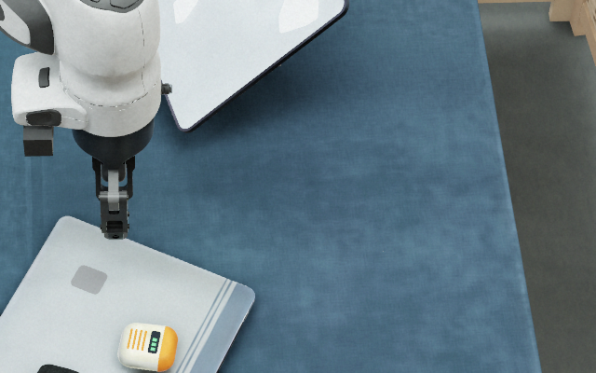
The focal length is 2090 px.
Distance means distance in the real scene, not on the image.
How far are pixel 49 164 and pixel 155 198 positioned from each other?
0.372 ft

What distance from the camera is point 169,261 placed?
2.028 m

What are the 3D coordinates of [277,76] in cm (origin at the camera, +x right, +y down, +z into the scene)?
(-2.2, -11.4, 217.5)

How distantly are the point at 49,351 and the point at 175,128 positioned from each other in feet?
0.957

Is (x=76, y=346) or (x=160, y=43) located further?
(x=160, y=43)

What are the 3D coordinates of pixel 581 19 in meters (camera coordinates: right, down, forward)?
(0.419, -0.247, 3.088)

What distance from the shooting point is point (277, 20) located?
6.714ft

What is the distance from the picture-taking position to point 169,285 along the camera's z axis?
6.602 ft

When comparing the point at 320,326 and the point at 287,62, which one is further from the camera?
the point at 287,62

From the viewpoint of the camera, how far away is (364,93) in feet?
7.112

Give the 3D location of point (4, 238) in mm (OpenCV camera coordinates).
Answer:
(-288, 51, 2050)

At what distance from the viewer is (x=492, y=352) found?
2005mm

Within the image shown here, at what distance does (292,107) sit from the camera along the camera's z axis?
2.154 meters

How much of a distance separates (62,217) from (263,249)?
199 mm

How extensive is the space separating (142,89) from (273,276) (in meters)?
0.313

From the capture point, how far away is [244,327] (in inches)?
79.01

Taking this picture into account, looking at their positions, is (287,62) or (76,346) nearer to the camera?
(76,346)

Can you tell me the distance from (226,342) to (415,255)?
8.48 inches

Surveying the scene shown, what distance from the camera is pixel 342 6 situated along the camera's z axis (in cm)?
200.5

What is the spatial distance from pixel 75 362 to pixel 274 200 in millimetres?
271

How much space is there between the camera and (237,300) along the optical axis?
200.7 cm
